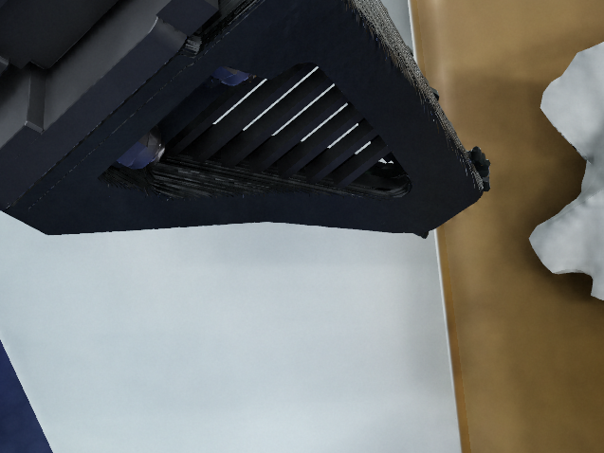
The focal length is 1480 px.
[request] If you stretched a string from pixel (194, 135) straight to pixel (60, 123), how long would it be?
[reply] 1.2 inches
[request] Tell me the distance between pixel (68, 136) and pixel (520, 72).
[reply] 6.7 inches
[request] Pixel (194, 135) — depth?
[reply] 9.3 inches
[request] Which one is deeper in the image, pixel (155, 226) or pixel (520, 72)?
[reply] pixel (520, 72)
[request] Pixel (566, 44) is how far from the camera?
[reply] 14.4 inches
